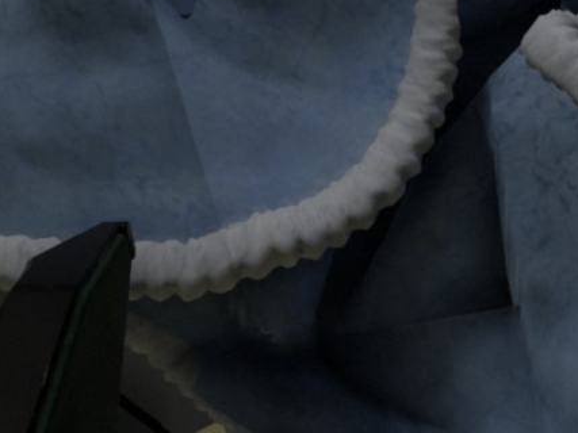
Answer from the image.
What advance is still needed to bring the fingertips level with the spot at (x=329, y=130)?
Answer: About 0.043 m
Distance the end effector must still advance to draw even with the spot at (x=206, y=191)?
Answer: About 0.033 m
How far sideways must you move the gripper to be aligned with the spot at (x=206, y=191)?
Answer: 0.025 m left
